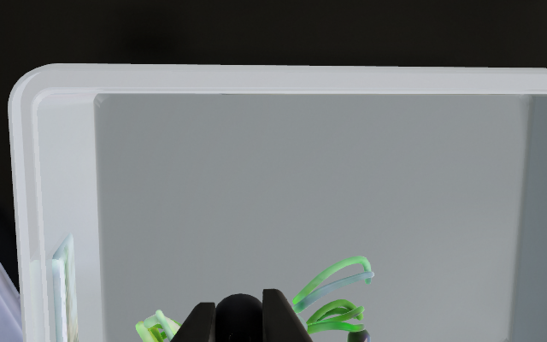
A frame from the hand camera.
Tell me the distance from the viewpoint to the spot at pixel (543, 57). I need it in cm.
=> 22.5 cm
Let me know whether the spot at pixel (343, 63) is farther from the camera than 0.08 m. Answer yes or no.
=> yes
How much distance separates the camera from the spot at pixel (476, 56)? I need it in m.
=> 0.220 m
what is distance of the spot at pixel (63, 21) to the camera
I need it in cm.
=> 19.3 cm
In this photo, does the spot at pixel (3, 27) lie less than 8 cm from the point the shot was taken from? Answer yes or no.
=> no
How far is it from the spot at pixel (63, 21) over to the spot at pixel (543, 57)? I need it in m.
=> 0.165 m
